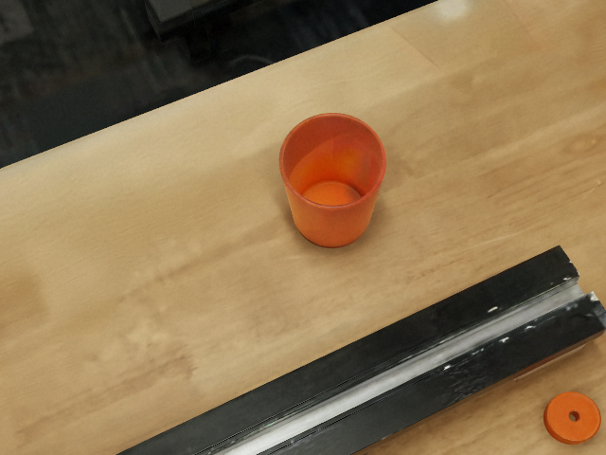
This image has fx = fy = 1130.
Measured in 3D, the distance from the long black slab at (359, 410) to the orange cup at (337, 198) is 19.8 cm.
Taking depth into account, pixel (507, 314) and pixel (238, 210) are 22.7 cm apart.
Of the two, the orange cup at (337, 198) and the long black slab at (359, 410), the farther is the orange cup.
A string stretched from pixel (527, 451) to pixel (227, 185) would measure 30.2 cm.
